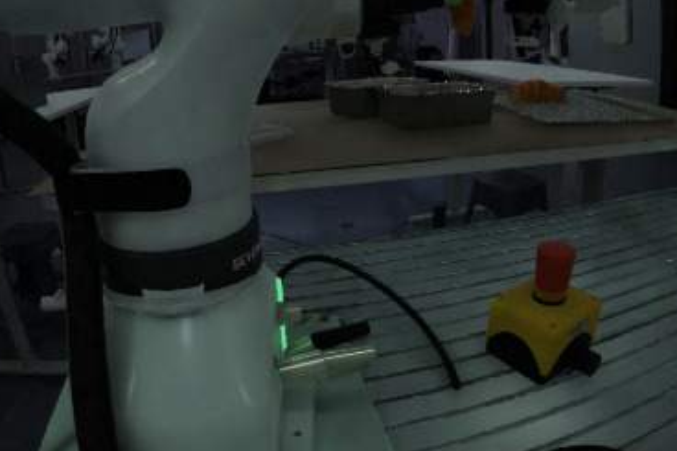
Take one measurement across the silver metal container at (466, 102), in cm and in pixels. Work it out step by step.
Physical size: about 18.3 cm
Edges: (380, 109), (492, 102)
Size in the image = sqrt((492 - 380)^2 + (109 - 102)^2) = 112 px
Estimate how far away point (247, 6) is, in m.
0.253
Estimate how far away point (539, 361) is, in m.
0.329
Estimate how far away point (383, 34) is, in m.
0.729
